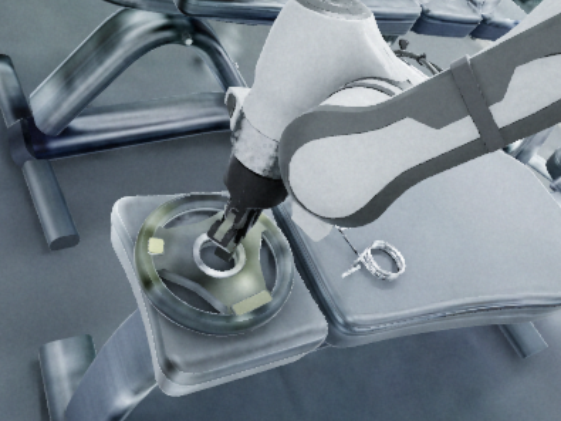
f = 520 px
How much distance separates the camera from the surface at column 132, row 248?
66.8 centimetres.

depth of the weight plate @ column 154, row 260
63.9 centimetres.

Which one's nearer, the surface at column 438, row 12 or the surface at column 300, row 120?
The surface at column 300, row 120.

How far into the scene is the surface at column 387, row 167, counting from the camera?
36.3 centimetres.

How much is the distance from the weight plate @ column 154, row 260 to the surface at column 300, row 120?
32.7 centimetres.

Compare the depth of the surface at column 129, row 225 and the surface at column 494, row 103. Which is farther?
The surface at column 129, row 225.

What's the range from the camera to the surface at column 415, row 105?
34.0 centimetres.

